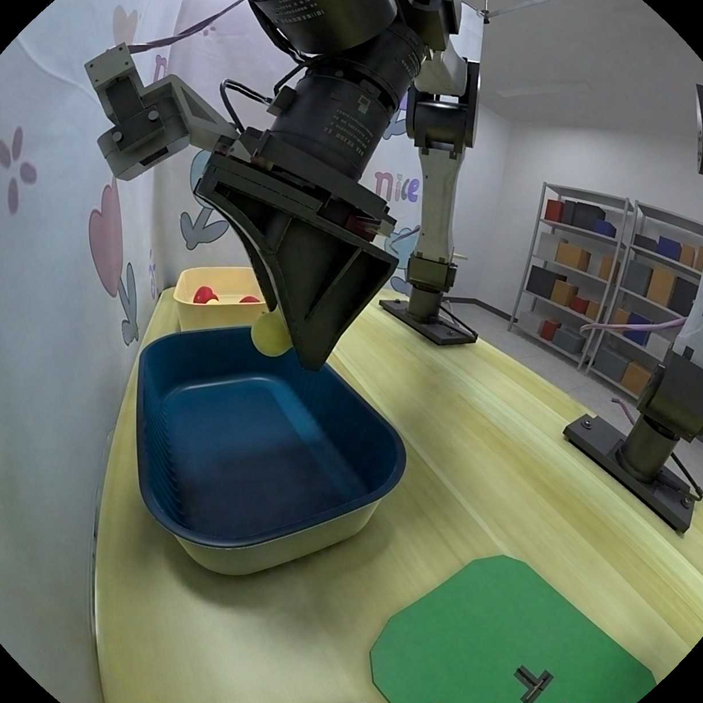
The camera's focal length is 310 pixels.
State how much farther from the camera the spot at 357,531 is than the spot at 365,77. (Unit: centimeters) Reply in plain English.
The spot at 357,531 is more remote from the camera than the spot at 365,77 by 7.2 centimeters.
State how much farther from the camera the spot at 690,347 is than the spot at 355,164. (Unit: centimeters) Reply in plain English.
The spot at 690,347 is more remote from the camera than the spot at 355,164 by 3.3 centimeters.
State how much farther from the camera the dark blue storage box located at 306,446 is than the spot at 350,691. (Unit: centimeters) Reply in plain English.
The dark blue storage box located at 306,446 is more remote from the camera than the spot at 350,691 by 16.9 centimeters.
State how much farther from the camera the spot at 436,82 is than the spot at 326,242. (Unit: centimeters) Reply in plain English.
The spot at 436,82 is more remote from the camera than the spot at 326,242 by 9.5 centimeters.
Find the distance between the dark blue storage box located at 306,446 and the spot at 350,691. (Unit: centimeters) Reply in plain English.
The dark blue storage box located at 306,446 and the spot at 350,691 sit about 19.4 centimeters from each other.
